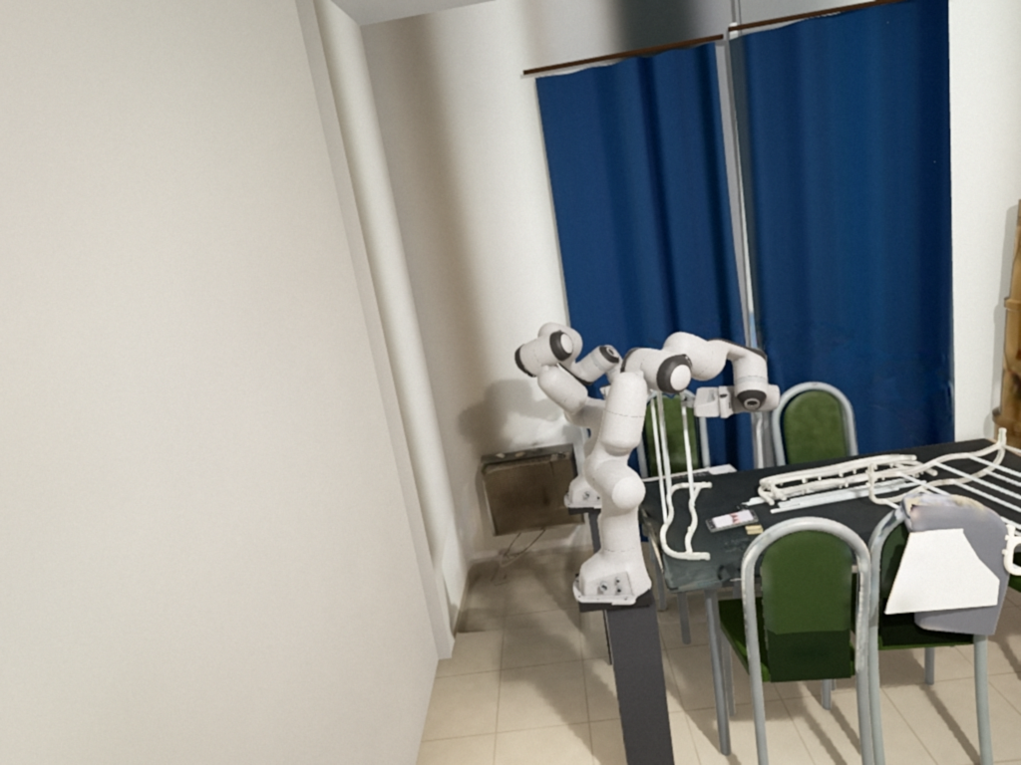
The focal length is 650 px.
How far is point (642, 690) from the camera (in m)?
1.905
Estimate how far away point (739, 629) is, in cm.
202.6
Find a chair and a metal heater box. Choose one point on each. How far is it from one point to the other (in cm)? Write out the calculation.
Chair: at (820, 422), depth ≈ 274.3 cm
Metal heater box: at (524, 489), depth ≈ 311.9 cm
Offset across the image ≈ 127.6 cm
Depth offset = 311.9 - 274.3 = 37.6 cm
Straight-line distance = √(offset across the image² + depth offset²) = √(127.6² + 37.6²) = 133.0 cm
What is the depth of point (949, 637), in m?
1.856
